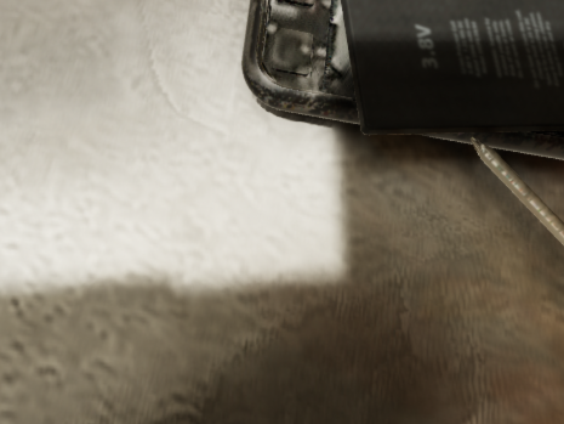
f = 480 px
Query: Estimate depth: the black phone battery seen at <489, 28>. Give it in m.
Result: 0.108 m.
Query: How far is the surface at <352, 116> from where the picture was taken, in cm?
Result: 10.2 cm.
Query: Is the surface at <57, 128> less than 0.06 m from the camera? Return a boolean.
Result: False
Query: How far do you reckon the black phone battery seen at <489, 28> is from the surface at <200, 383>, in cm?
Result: 9.6 cm.
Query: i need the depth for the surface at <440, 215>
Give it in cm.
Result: 10.6 cm.
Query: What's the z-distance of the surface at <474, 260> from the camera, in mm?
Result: 104 mm.
